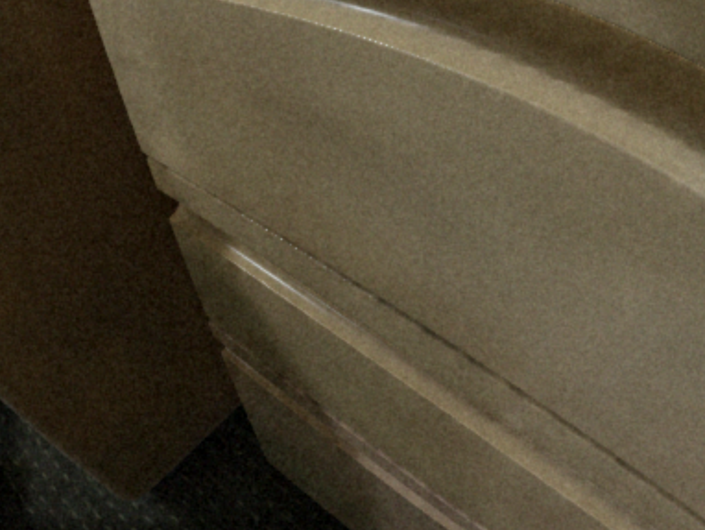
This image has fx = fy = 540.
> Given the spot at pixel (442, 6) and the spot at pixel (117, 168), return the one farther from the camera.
the spot at pixel (117, 168)
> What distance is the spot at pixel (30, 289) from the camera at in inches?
12.3 inches
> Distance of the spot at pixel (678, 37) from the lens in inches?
2.8 inches
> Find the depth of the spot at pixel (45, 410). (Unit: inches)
14.6 inches
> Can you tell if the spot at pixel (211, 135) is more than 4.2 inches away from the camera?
yes
